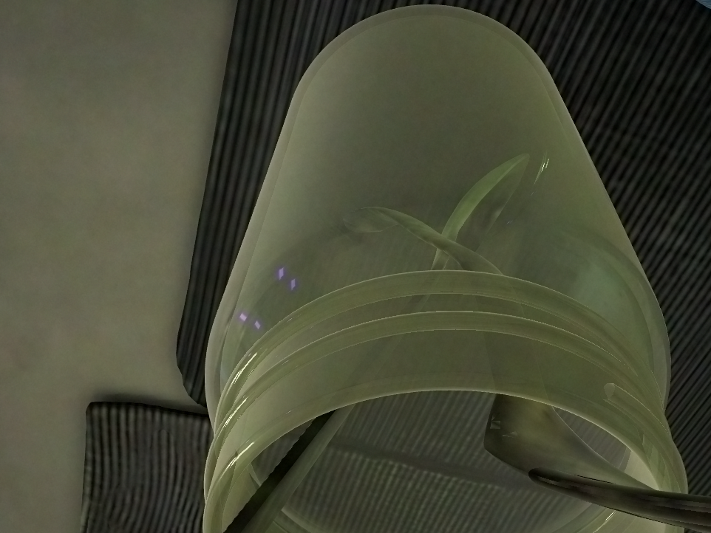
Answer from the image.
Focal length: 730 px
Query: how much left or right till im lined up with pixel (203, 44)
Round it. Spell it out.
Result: Left by two inches
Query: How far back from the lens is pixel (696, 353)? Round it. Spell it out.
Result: Ten inches
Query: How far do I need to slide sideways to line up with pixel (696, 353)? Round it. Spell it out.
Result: Right by four inches
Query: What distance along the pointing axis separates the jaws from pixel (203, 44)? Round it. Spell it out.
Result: Five inches
